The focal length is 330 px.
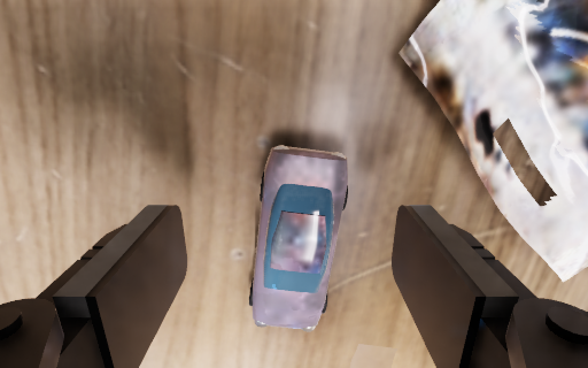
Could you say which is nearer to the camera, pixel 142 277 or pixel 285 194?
pixel 142 277

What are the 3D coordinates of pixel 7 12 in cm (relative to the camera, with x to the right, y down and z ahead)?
(-8.8, -5.3, 10.1)

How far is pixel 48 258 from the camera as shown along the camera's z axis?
128 millimetres

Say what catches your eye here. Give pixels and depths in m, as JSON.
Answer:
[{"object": "small mauve toy car", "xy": [296, 245], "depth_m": 0.104}]

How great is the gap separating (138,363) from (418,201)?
10.0 cm

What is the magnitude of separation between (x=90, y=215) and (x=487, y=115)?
0.474 ft

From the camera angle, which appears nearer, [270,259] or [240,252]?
[270,259]

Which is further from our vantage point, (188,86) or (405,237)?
(188,86)

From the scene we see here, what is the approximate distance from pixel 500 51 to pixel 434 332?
8.8 centimetres

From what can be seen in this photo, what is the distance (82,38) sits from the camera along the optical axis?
4.07 inches

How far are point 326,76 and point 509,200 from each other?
0.076 metres

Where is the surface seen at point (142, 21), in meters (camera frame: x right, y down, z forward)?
(-0.047, -0.051, 0.102)

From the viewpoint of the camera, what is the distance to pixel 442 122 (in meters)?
0.112

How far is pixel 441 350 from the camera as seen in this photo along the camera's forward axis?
0.061 metres

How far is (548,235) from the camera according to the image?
0.114 meters

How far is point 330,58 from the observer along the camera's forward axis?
10.6 centimetres

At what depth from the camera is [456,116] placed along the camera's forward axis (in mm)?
104

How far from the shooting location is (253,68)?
0.106 m
